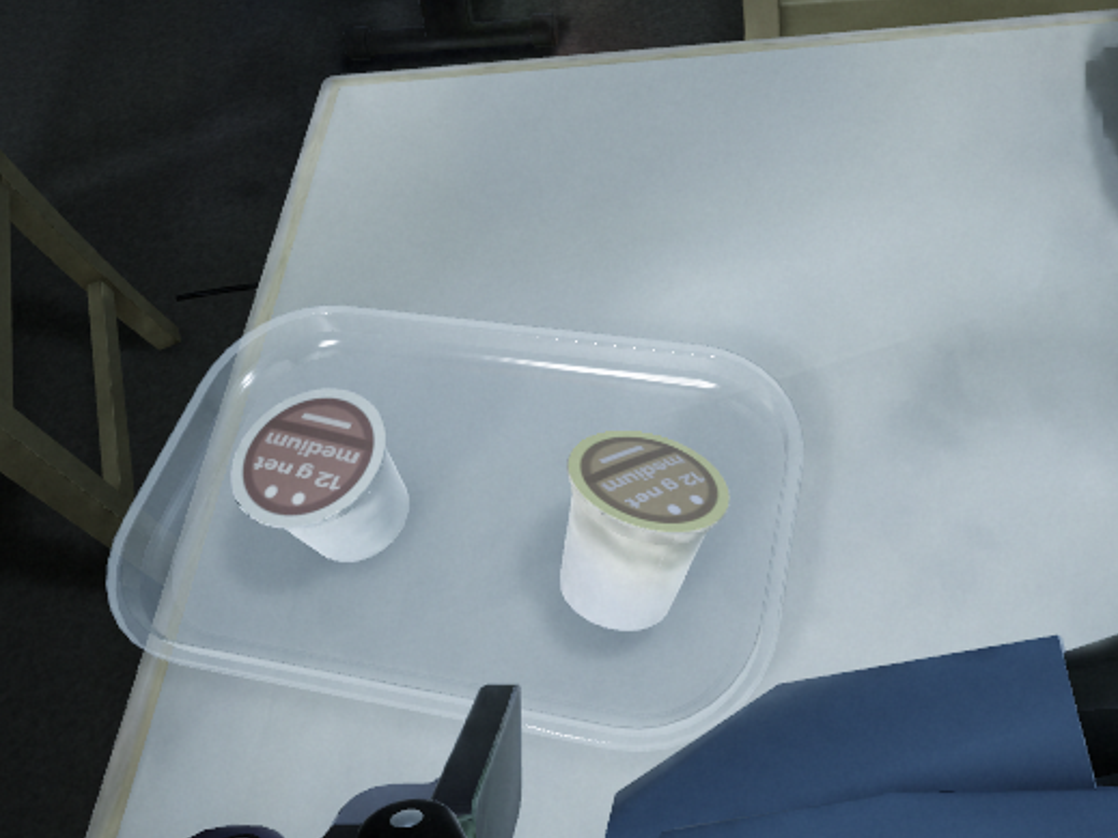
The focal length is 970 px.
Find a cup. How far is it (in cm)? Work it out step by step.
Position in the image: (617, 515)
Opposite edges: (639, 628), (651, 433)
Size in pixels = √((651 - 639)² + (628 - 433)²) = 195 px
Actual size ≈ 6.0 cm
Distance = focal length × actual size / size in pixels = 970 × 6.0 / 195 = 29.8 cm
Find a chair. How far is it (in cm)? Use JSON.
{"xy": [37, 468], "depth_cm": 88.9}
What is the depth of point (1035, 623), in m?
0.31
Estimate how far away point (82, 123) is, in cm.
171.1
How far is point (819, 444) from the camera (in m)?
0.35
